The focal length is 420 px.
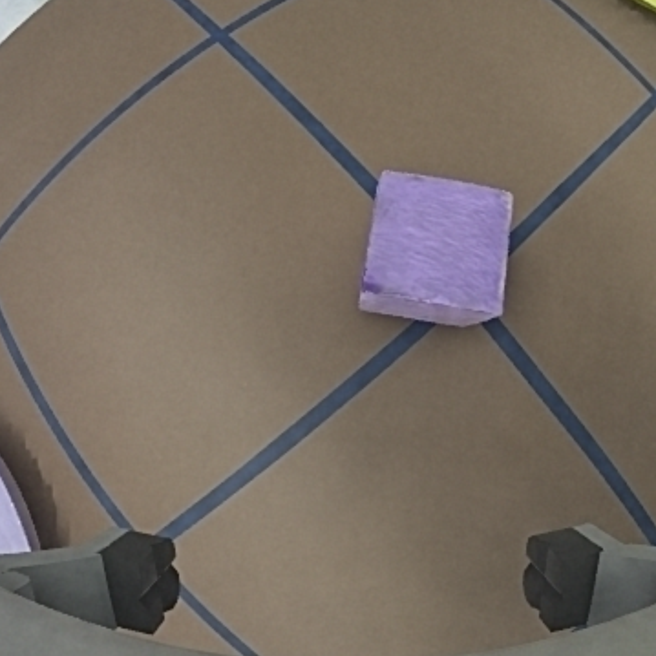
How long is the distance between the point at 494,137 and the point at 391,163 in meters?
0.070

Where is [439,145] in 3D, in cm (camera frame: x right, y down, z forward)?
(6.7, -11.1, 23.3)

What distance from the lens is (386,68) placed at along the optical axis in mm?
239

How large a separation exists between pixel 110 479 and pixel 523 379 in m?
0.257

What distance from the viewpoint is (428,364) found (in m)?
0.225

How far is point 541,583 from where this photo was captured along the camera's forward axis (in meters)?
0.070

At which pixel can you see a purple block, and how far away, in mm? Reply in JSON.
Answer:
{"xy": [450, 229], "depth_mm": 168}

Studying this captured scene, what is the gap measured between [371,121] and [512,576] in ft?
0.971

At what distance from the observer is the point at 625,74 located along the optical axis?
0.228 metres

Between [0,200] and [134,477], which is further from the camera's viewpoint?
[0,200]

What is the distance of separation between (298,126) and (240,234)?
77mm

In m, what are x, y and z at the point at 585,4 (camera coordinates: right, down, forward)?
(0.215, -0.272, 0.234)

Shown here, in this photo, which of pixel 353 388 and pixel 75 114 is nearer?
pixel 353 388

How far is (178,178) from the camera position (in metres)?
0.242

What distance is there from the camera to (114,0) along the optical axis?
0.858 feet

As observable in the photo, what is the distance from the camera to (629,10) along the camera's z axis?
0.757 feet

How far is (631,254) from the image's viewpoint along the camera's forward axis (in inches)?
8.67
